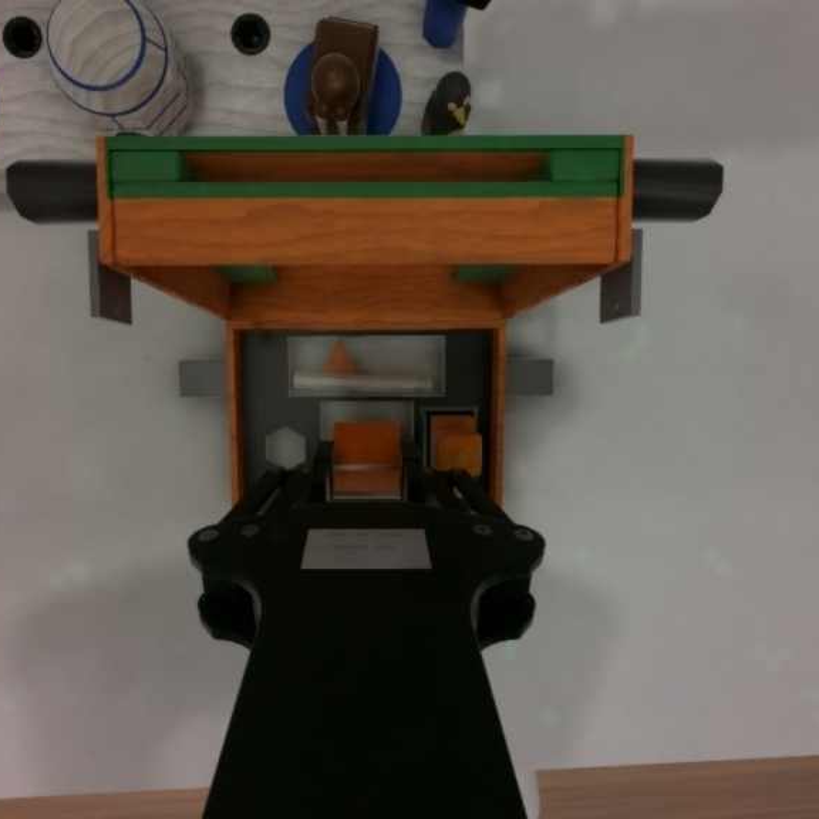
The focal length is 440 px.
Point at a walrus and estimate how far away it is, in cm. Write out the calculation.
Location: (333, 101)
Endpoints: (310, 73), (373, 83)
Apparent span = √((373 - 310)² + (83 - 73)²) = 64 px
Real span ≈ 2.1 cm
Depth = focal length · real span / apparent span = 440 · 2.1 / 64 = 14.4 cm
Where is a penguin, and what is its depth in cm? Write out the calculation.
Location: (451, 97)
Endpoints: (429, 99), (470, 112)
Apparent span = √((470 - 429)² + (112 - 99)²) = 43 px
Real span ≈ 1.4 cm
Depth = focal length · real span / apparent span = 440 · 1.4 / 43 = 14.3 cm
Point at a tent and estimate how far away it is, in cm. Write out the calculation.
Location: (357, 454)
Endpoints: (366, 422), (366, 491)
Apparent span = 491 - 422 = 69 px
Real span ≈ 2.9 cm
Depth = focal length · real span / apparent span = 440 · 2.9 / 69 = 18.5 cm
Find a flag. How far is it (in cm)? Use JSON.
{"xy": [333, 380], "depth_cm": 19.7}
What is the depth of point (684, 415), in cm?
21.1
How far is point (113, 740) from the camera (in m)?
0.225
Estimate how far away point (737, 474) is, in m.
0.214
